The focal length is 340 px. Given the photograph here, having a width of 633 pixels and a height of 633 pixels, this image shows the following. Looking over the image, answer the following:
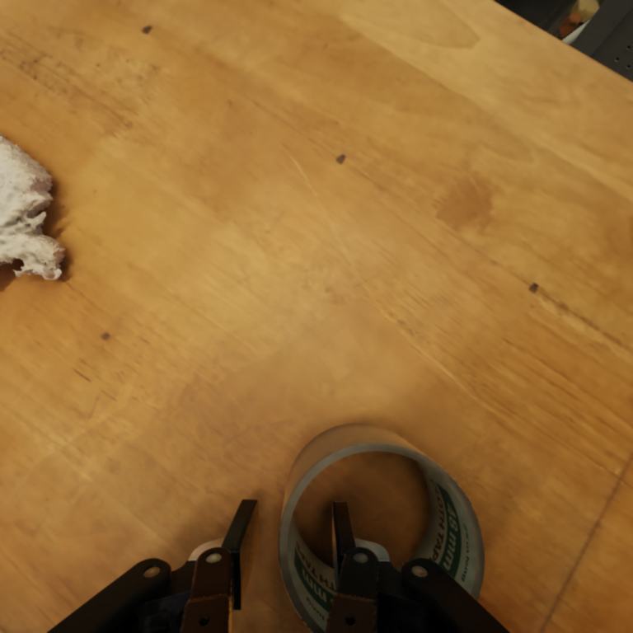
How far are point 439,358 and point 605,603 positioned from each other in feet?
0.47

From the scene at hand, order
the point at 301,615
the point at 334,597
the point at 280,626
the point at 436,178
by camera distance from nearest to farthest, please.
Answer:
the point at 334,597
the point at 301,615
the point at 280,626
the point at 436,178

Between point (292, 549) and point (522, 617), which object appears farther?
point (522, 617)

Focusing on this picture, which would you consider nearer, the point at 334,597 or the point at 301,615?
the point at 334,597

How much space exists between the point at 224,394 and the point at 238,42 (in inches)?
8.67

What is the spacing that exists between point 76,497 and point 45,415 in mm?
46

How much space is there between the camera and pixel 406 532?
176 mm

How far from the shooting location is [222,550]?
0.392 ft

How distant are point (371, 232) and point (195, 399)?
0.14 meters

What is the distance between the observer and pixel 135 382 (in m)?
0.19

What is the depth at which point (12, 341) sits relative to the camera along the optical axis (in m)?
0.19

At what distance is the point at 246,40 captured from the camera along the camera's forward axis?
0.722 ft

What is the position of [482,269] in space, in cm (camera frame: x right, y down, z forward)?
(9.5, -2.7, 19.7)

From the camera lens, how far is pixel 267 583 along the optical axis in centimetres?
17.3

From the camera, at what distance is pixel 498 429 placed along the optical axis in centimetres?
18.3

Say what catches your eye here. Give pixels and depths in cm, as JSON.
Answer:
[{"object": "tape roll", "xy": [305, 581], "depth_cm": 14.3}]

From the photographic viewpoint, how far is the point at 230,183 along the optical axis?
205mm

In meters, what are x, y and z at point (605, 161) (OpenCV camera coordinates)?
(0.174, -0.093, 0.207)
